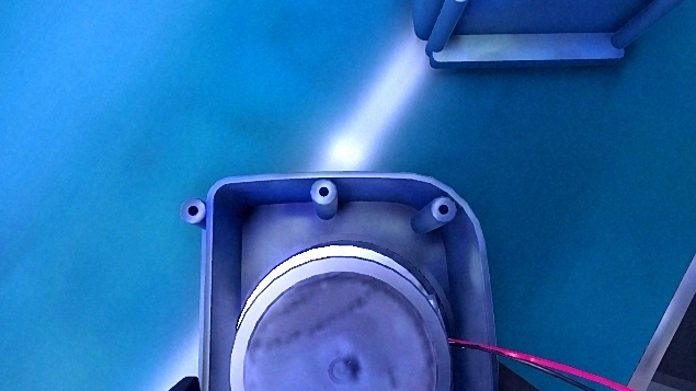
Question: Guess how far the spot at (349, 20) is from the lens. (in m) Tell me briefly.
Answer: Around 0.163 metres.

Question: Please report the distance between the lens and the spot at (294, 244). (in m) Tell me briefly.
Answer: About 0.122 metres.

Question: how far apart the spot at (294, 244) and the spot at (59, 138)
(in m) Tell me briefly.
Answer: Best guess: 0.092 metres.

